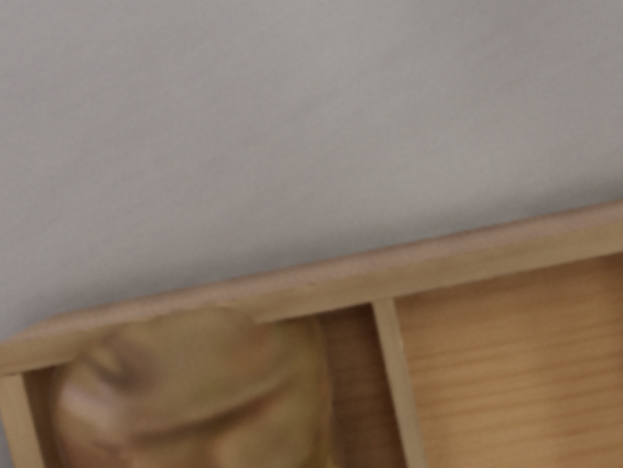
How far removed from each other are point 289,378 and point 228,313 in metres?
0.020

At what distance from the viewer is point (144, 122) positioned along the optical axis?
0.808 feet

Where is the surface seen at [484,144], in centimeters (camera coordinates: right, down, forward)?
(4.2, -2.2, 24.7)

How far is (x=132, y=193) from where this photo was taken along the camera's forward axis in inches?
9.75

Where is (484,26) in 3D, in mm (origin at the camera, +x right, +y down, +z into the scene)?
(41, -49, 244)

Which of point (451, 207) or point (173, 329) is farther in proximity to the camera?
point (451, 207)

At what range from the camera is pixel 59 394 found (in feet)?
0.652

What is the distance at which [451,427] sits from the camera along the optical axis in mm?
248

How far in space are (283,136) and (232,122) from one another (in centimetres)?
1.3

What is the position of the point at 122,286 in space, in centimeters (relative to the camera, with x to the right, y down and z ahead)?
(-4.6, 1.3, 25.0)

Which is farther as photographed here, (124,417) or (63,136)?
(63,136)

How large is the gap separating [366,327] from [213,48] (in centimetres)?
7.6

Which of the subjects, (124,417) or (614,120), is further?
(614,120)

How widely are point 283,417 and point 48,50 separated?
0.349 ft

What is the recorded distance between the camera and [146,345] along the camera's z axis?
19.4cm

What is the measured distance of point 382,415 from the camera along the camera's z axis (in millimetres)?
247

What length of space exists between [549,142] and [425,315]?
51mm

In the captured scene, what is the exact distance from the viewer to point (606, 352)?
9.68 inches

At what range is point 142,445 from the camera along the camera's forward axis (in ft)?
0.643

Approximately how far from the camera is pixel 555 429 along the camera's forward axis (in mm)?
248
